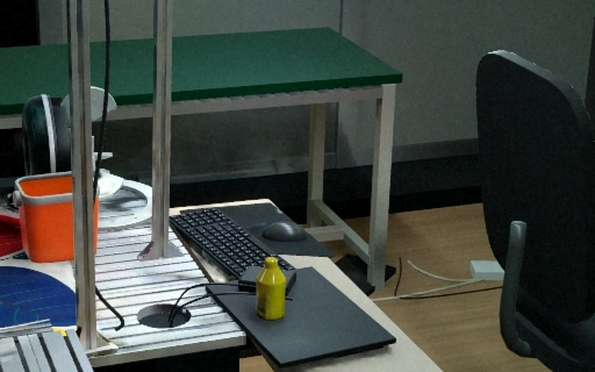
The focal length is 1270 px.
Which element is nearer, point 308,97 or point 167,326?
point 167,326

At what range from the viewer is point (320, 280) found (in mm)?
2517

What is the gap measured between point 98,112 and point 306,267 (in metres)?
0.604

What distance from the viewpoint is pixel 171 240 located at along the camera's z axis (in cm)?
272.3

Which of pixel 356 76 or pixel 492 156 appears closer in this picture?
pixel 492 156

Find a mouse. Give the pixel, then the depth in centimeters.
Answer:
(300, 234), 275.9 centimeters

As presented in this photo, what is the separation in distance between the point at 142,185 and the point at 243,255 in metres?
0.446

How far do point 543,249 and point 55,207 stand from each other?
41.79 inches

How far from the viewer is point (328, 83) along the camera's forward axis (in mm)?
3893

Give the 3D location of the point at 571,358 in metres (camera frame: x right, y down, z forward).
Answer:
(0.604, 0.381, 2.807)

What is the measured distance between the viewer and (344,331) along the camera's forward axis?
231.6cm

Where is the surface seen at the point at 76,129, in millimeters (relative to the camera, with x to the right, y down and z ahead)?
(-358, -91, 2059)

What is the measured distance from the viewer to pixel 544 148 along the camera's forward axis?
2.677 metres

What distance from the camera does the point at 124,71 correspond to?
12.815 ft

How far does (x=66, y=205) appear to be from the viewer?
2542mm

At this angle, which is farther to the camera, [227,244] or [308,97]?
[308,97]

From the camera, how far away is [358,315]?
2.379 meters

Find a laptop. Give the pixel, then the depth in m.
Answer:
(300, 337), 2.291 m

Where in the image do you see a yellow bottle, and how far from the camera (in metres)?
(271, 301), 2.332 metres

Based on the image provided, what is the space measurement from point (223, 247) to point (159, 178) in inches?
8.65
